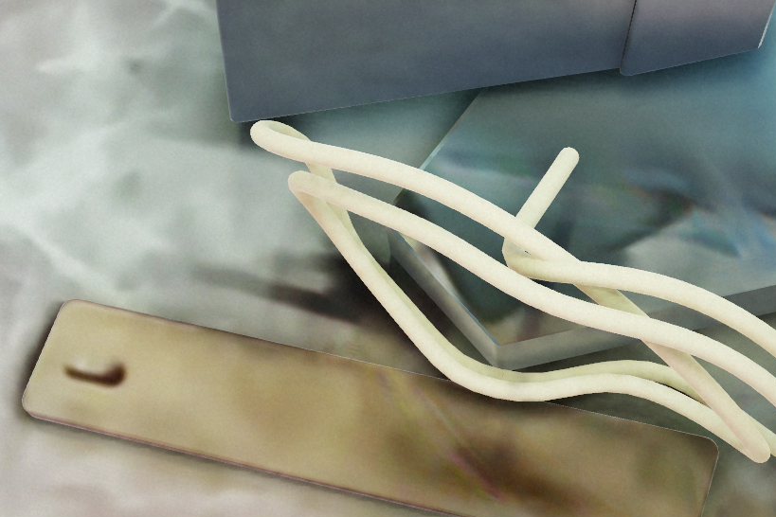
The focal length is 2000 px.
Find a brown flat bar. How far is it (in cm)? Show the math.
Position in the image: (207, 402)
Endpoints: (41, 351), (704, 506)
Size in the image = √((704 - 41)² + (506 - 351)²) = 681 px
Physical size ≈ 12.5 cm
Depth = focal length · physical size / size in the image = 2000 · 12.5 / 681 = 36.7 cm
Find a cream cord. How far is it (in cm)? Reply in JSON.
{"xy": [619, 377], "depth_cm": 36.1}
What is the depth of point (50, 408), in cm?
36.8
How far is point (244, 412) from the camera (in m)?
0.37
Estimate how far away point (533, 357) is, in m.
0.37
